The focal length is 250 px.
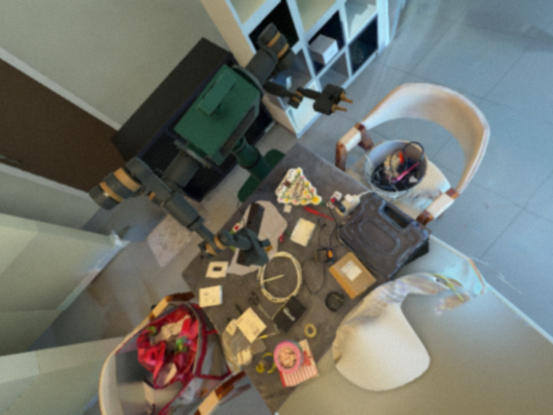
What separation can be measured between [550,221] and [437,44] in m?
1.571

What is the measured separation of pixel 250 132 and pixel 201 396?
73.23 inches

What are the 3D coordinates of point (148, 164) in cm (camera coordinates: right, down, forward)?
(-89.5, -30.3, 176.8)

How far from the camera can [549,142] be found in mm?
1461

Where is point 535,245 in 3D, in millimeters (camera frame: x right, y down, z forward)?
(1474, 215, 1337)

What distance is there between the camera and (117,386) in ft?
3.853

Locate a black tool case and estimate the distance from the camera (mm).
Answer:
(395, 245), 845 mm

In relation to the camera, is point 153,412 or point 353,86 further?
point 353,86

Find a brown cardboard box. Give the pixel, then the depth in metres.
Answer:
(361, 279), 0.921 metres

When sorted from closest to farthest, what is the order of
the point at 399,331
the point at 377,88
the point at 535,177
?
1. the point at 399,331
2. the point at 535,177
3. the point at 377,88

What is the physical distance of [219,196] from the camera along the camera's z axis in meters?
2.351

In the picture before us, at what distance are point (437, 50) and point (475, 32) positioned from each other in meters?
0.283

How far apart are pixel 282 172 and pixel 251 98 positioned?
41.8cm

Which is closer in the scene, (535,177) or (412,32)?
(535,177)

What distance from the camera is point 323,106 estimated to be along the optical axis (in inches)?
45.49

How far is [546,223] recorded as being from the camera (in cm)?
134.8

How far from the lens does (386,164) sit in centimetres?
127.2

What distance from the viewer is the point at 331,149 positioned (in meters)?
2.040

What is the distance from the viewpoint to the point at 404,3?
7.302 feet
